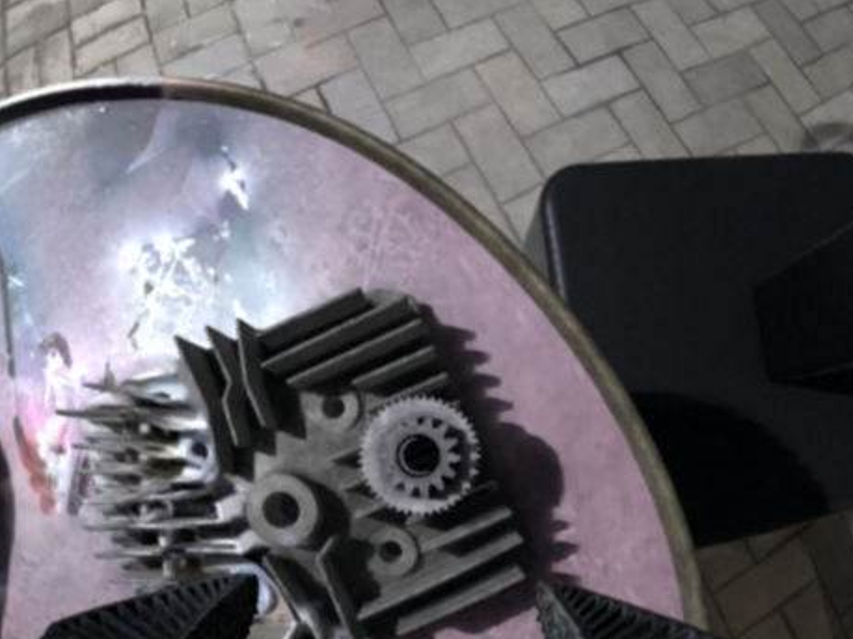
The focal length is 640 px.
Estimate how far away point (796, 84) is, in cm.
136.6
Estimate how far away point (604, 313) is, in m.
0.854
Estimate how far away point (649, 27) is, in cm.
141.6
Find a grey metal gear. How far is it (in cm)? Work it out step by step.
Location: (446, 490)
Edges: (359, 455), (480, 455)
Size in the image = 480 − 359 = 121 px
Actual size ≈ 4.0 cm
Distance = focal length × actual size ÷ size in the image = 640 × 4.0 ÷ 121 = 21.2 cm
